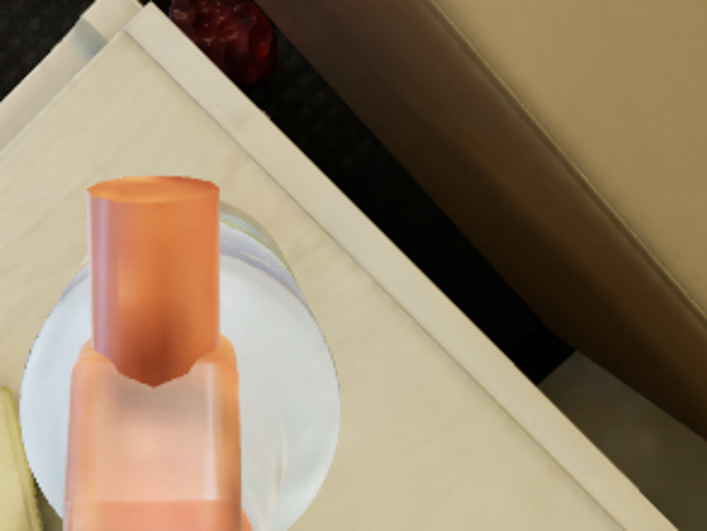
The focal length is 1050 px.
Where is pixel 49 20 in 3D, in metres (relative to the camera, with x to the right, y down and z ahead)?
(-0.338, -0.273, 1.122)

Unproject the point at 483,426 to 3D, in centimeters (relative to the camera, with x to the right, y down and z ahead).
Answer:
(5.7, 7.1, 50.0)

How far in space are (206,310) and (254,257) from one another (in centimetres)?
18.3

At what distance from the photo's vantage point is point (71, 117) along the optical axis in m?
0.442

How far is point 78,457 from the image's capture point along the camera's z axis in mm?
111

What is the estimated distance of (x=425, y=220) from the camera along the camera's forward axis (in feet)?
4.073

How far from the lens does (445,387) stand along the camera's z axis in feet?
1.618

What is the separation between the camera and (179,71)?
44.2 cm

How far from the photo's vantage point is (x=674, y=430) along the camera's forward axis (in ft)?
3.184

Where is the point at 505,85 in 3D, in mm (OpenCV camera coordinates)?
(71, -86, 513)

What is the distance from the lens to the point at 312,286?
0.474 meters

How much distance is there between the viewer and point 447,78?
0.592 m

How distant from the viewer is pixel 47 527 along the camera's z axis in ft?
1.553
